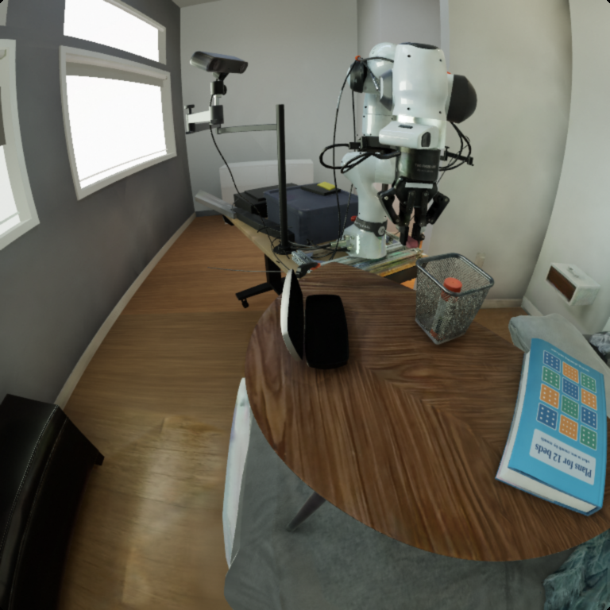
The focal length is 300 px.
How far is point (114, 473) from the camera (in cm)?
107.3
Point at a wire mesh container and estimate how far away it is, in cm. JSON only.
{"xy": [457, 330], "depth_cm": 42.0}
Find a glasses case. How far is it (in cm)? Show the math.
Position in the image: (321, 317)
Edge pixels: (304, 332), (347, 332)
Span in pixels = 347 - 304 = 43 px
True span ≈ 6.6 cm
Distance from the camera = focal length * true span / span in pixels = 300 * 6.6 / 43 = 46.0 cm
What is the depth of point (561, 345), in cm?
67.7
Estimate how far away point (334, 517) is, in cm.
61.9
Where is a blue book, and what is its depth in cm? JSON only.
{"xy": [557, 403], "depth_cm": 27.4}
